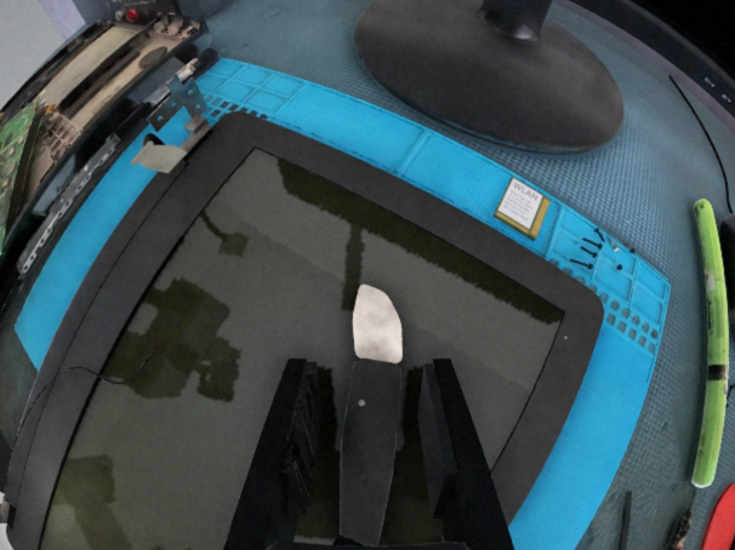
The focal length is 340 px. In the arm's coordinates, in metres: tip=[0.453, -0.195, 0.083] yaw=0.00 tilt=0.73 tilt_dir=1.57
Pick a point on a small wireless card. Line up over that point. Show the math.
Small wireless card: at (533, 205)
Spot straight below the gripper: (369, 391)
Offset right in the picture ≈ 0.089 m
Offset up in the picture ≈ 0.093 m
Picture right, in the arm's axes = (cos(yaw), sin(yaw)) = (cos(0.00), sin(0.00)) = (1.000, 0.000)
Picture up, in the arm's axes = (-sin(yaw), cos(yaw)) = (0.000, 1.000)
Move = offset right × picture right + offset up × picture up = 0.089 × (1.000, 0.000) + 0.093 × (0.000, 1.000) = (0.089, 0.093) m
New position = tip + move = (0.453, -0.195) + (0.089, 0.093) = (0.542, -0.102) m
Length of the move = √(0.089² + 0.093²) = 0.129 m
Lined up before moving (within 0.02 m)? 0.129 ≥ 0.02, so no
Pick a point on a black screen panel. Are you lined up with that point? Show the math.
Black screen panel: at (135, 278)
Spot straight below the gripper: (369, 391)
Offset right in the picture ≈ -0.120 m
Offset up in the picture ≈ 0.048 m
Picture right, in the arm's axes = (cos(yaw), sin(yaw)) = (cos(0.00), sin(0.00)) = (1.000, 0.000)
Picture up, in the arm's axes = (-sin(yaw), cos(yaw)) = (0.000, 1.000)
Move = offset right × picture right + offset up × picture up = -0.120 × (1.000, 0.000) + 0.048 × (0.000, 1.000) = (-0.120, 0.048) m
New position = tip + move = (0.453, -0.195) + (-0.120, 0.048) = (0.333, -0.147) m
Length of the move = √((-0.120)² + 0.048²) = 0.129 m
Lined up (within 0.02 m)? 0.129 ≥ 0.02, so no
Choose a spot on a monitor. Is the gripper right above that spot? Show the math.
Monitor: at (465, 51)
Spot straight below the gripper: (369, 391)
Offset right in the picture ≈ 0.066 m
Offset up in the picture ≈ 0.212 m
Picture right, in the arm's axes = (cos(yaw), sin(yaw)) = (cos(0.00), sin(0.00)) = (1.000, 0.000)
Picture up, in the arm's axes = (-sin(yaw), cos(yaw)) = (0.000, 1.000)
Move = offset right × picture right + offset up × picture up = 0.066 × (1.000, 0.000) + 0.212 × (0.000, 1.000) = (0.066, 0.212) m
New position = tip + move = (0.453, -0.195) + (0.066, 0.212) = (0.519, 0.017) m
Length of the move = √(0.066² + 0.212²) = 0.222 m
Lined up (within 0.02 m)? 0.222 ≥ 0.02, so no
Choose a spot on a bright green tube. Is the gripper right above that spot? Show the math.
Bright green tube: at (710, 245)
Spot straight below the gripper: (369, 391)
Offset right in the picture ≈ 0.245 m
Offset up in the picture ≈ 0.076 m
Picture right, in the arm's axes = (cos(yaw), sin(yaw)) = (cos(0.00), sin(0.00)) = (1.000, 0.000)
Picture up, in the arm's axes = (-sin(yaw), cos(yaw)) = (0.000, 1.000)
Move = offset right × picture right + offset up × picture up = 0.245 × (1.000, 0.000) + 0.076 × (0.000, 1.000) = (0.245, 0.076) m
New position = tip + move = (0.453, -0.195) + (0.245, 0.076) = (0.698, -0.119) m
Length of the move = √(0.245² + 0.076²) = 0.257 m
Lined up (within 0.02 m)? 0.257 ≥ 0.02, so no
